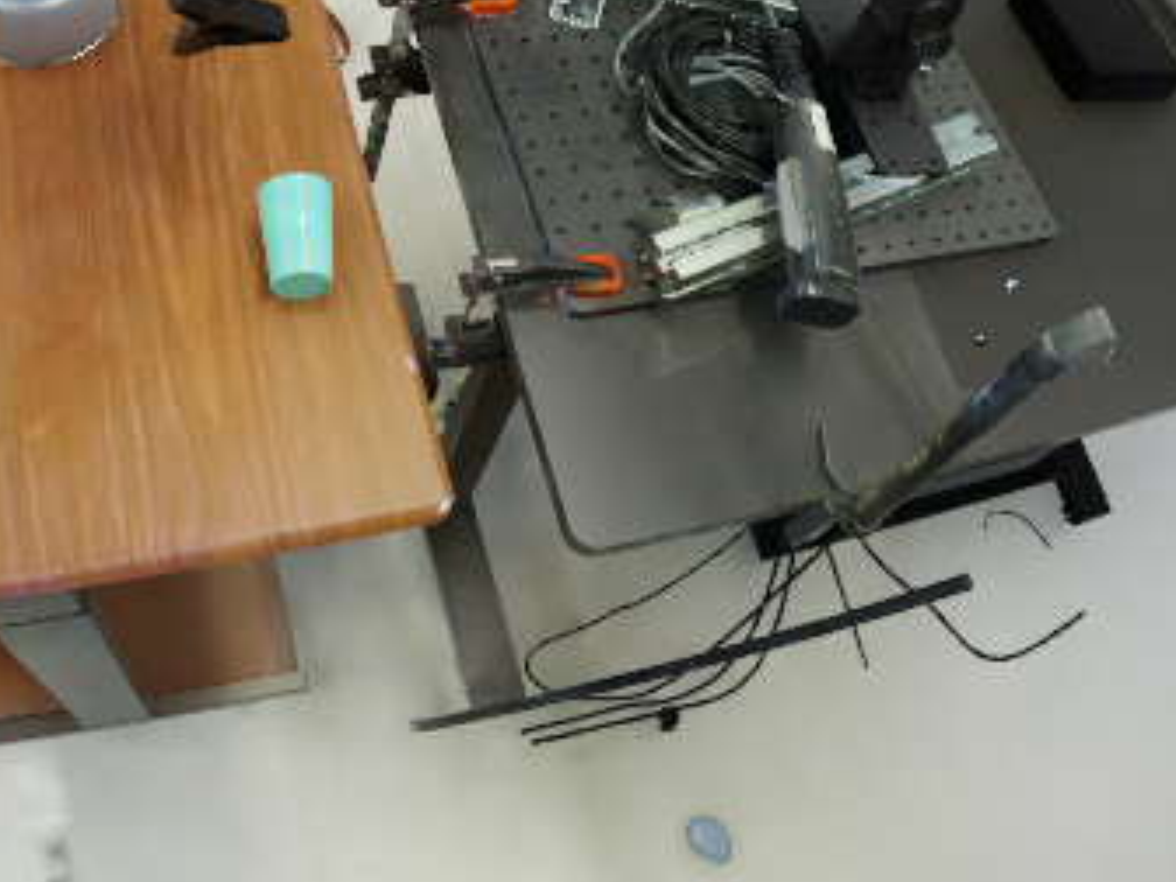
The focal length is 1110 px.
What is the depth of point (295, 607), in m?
1.338
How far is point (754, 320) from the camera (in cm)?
76.9
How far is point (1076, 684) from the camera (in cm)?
150.7
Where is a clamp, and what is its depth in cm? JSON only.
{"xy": [467, 334], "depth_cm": 75.0}
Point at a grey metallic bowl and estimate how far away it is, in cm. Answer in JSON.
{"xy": [92, 19], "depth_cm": 73.7}
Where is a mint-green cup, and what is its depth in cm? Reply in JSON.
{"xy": [306, 197], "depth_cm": 67.2}
